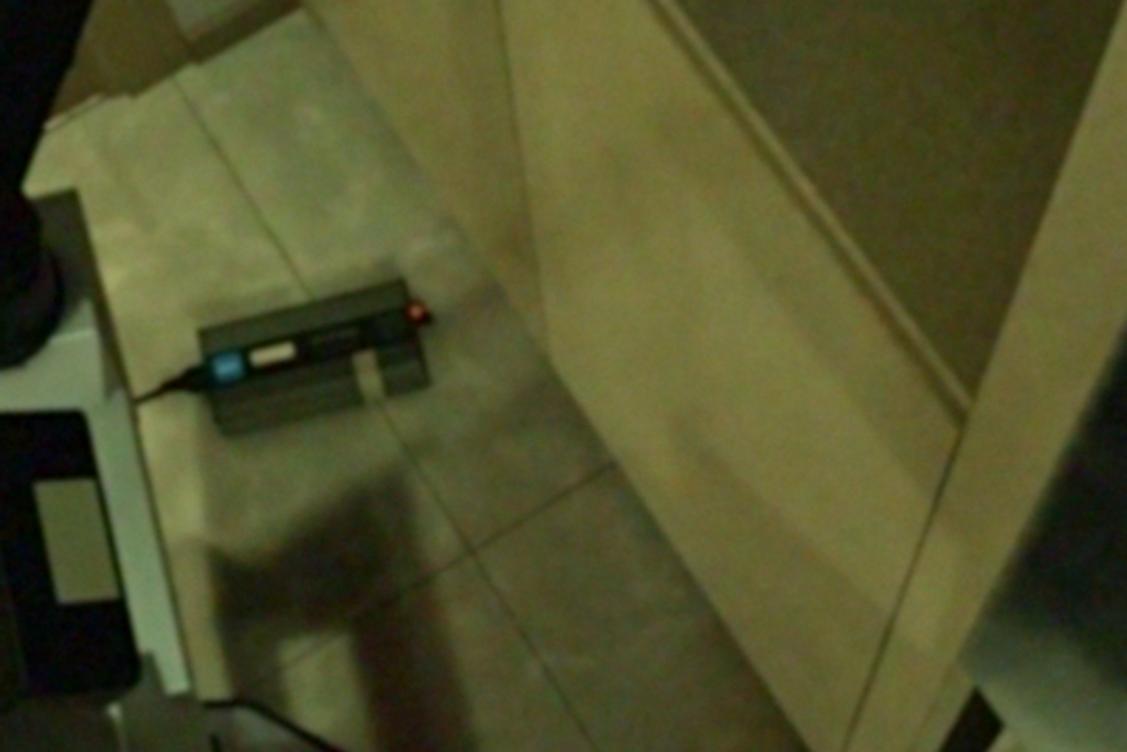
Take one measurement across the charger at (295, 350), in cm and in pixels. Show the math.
True span: about 10.7 cm
Edges: (285, 307), (312, 416)
Span in pixels = sqrt((312 - 285)^2 + (416 - 307)^2) = 112 px
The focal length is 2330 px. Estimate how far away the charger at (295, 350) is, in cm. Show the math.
Depth = focal length * true span / span in pixels = 2330 * 10.7 / 112 = 222.6 cm
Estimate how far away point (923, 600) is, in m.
1.339
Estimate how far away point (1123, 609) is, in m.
0.706
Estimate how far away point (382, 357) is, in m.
2.197
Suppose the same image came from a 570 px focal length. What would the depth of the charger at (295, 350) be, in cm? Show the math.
Depth = focal length * true span / span in pixels = 570 * 10.7 / 112 = 54.5 cm
